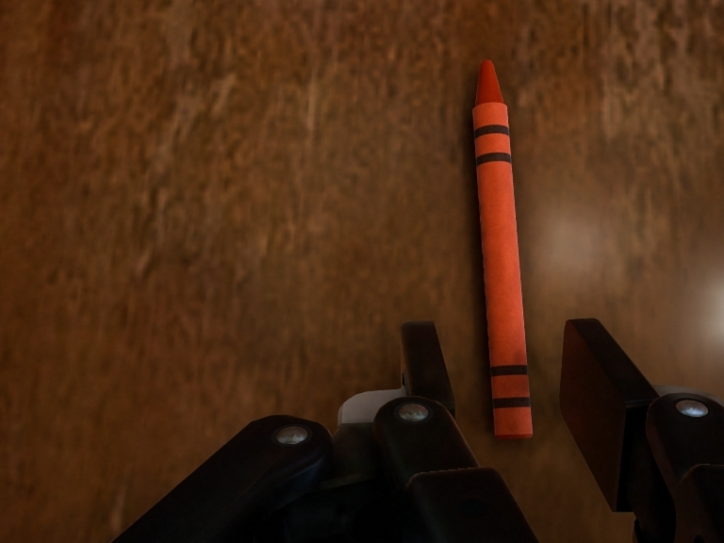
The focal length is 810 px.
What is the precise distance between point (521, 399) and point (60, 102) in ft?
0.417

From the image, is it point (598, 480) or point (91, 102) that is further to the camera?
point (91, 102)

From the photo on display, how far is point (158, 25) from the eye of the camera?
0.644 ft

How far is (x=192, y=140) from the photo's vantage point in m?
0.191

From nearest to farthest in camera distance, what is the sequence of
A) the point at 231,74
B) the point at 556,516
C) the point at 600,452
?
1. the point at 600,452
2. the point at 556,516
3. the point at 231,74

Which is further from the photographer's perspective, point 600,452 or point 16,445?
point 16,445

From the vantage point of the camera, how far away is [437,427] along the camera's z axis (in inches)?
4.60

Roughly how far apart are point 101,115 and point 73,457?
7.9cm

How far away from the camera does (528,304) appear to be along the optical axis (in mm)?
183

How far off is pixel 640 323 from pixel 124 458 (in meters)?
0.118

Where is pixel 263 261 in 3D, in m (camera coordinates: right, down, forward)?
(-0.023, -0.002, 0.185)

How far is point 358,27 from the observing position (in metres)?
0.196

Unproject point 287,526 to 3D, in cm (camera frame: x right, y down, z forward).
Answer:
(-1.0, 3.6, 11.4)

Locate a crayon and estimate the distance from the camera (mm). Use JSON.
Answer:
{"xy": [511, 347], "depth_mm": 173}

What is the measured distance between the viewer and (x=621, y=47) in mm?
196

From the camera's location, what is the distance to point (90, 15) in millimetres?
197

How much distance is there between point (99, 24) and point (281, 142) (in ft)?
0.178

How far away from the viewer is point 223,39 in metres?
0.196
